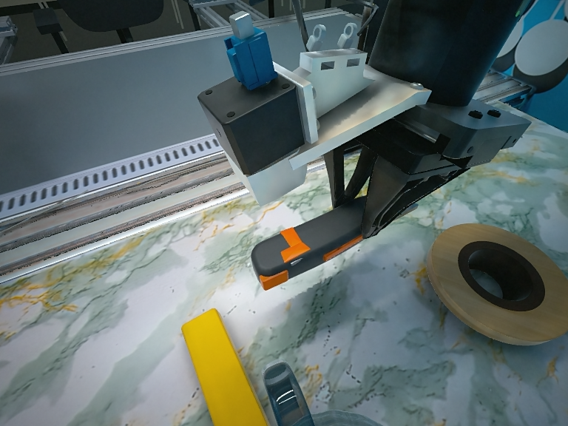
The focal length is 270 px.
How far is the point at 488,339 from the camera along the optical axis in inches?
8.06

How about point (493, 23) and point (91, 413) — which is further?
point (91, 413)

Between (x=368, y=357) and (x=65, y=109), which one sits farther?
(x=65, y=109)

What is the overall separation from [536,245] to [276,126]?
0.30m

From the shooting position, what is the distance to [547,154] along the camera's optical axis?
1.128ft

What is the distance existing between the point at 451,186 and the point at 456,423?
0.761 feet

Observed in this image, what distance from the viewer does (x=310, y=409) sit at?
179 mm

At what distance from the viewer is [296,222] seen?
0.918 feet

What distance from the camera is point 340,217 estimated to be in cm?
20.0

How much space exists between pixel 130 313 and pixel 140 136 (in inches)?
10.33

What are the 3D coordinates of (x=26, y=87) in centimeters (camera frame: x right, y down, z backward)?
(-47.0, -22.9, -48.5)

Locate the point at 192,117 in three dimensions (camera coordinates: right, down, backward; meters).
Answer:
(-0.142, -0.149, -0.412)

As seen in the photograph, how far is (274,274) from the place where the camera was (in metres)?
0.17

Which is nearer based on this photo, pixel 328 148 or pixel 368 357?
pixel 328 148

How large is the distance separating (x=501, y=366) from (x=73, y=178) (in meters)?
0.46

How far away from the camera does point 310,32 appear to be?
0.65 meters

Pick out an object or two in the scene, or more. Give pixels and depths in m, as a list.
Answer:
- yellow block [209,336]: 0.195 m
- wooden dripper stand ring [505,256]: 0.222 m

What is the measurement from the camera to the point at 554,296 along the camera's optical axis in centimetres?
19.7
